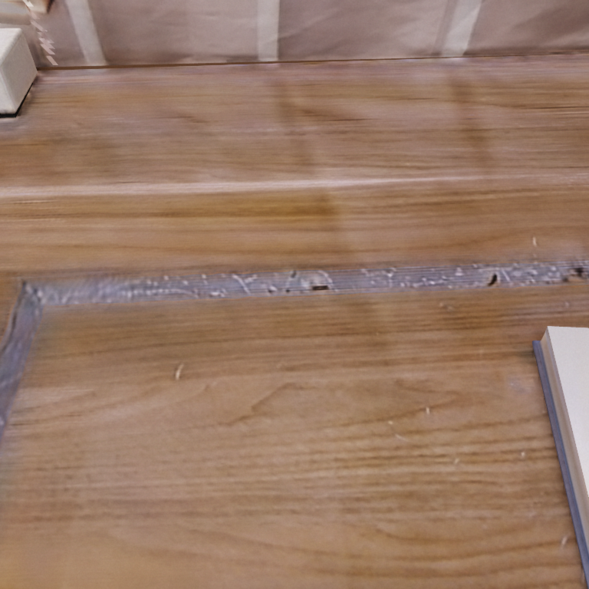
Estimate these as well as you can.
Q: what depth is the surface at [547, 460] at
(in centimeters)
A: 30.8
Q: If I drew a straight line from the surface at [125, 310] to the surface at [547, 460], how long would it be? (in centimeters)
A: 25.8
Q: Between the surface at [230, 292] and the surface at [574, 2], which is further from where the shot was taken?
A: surface at [574, 2]
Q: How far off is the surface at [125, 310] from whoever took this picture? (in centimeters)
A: 37.4
